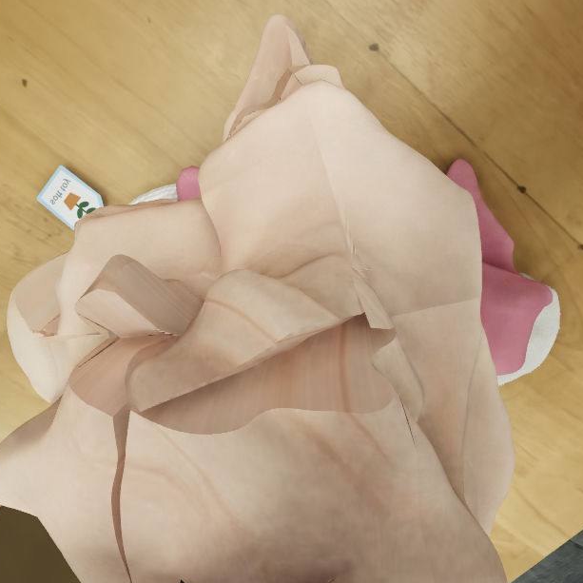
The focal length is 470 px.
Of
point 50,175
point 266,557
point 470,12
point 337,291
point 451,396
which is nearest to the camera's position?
point 266,557

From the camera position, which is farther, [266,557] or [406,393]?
[406,393]

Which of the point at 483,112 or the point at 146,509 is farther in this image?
the point at 483,112

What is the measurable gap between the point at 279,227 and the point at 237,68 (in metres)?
0.204

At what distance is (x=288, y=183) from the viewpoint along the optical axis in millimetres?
168

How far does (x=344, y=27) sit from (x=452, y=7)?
6.9 cm

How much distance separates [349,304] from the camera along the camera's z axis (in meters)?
0.118

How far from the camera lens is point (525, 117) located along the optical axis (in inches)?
13.00

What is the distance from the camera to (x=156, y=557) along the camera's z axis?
10.0cm

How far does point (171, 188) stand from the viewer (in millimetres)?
333

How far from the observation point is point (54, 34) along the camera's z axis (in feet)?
1.031

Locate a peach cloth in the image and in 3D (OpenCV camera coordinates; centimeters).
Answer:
(284, 399), at (-0.2, 2.4, 10.4)

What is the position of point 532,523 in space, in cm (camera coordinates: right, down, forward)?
(23.4, 22.6, 44.7)

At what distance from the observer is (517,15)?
12.24 inches

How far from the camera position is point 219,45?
31.6 cm

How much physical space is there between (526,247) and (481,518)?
9.64 inches

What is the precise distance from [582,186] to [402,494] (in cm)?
33.0

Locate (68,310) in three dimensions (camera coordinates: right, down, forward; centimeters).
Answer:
(-7.7, 0.7, 16.2)
